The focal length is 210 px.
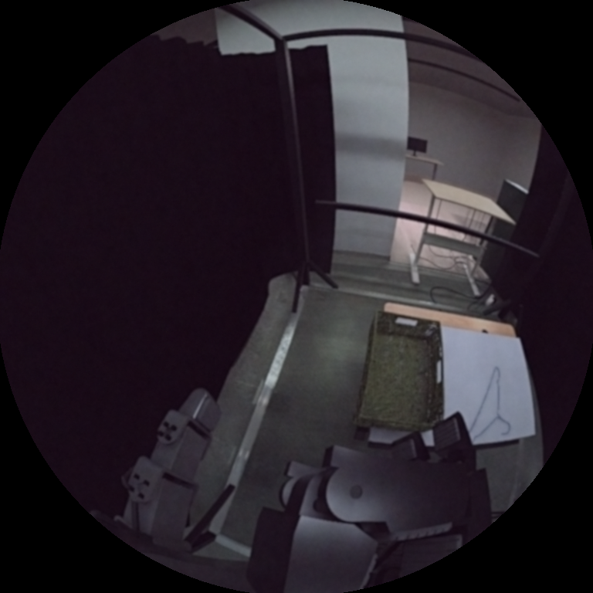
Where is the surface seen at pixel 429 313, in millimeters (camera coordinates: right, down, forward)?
(614, 80, 815)

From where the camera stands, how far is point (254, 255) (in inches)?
57.19

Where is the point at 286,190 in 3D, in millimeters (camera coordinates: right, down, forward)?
(-77, -789, 1398)

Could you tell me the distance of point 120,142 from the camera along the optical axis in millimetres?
353

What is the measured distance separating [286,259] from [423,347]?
1447 millimetres

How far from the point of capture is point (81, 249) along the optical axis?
14.47 inches

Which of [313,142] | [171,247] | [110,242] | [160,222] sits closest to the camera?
[110,242]

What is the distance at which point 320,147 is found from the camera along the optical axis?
111.9 centimetres

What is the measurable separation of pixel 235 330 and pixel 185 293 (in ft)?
1.76

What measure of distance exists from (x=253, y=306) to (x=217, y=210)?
2.652 ft

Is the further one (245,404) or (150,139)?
(245,404)

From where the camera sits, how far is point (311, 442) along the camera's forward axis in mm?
993

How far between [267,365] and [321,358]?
378 mm

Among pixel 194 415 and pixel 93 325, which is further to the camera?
pixel 93 325

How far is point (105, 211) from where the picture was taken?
1.347 feet

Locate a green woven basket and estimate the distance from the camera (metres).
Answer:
(380, 390), 0.603 metres

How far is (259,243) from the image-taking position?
157.1cm

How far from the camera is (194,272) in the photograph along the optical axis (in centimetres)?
91.0
